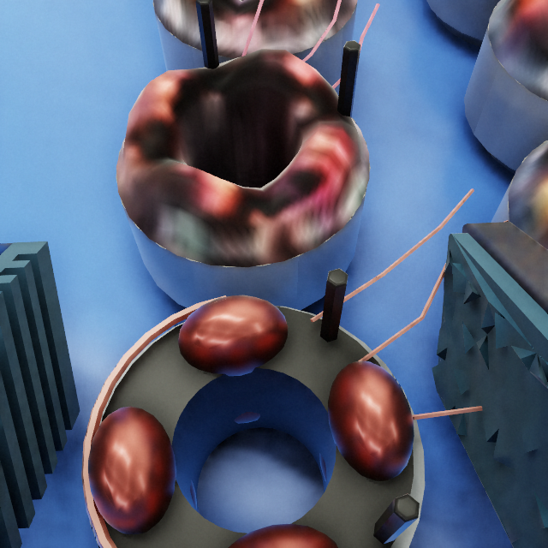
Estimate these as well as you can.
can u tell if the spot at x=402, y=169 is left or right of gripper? Right.
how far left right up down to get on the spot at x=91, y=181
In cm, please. Left by 2.9 cm / up by 0.8 cm.
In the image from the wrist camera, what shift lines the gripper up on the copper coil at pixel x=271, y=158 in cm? Right by 0.4 cm / up by 1.5 cm.
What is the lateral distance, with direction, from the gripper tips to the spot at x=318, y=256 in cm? Right by 0.9 cm.
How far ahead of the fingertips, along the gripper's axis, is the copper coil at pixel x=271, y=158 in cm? 2.6 cm.
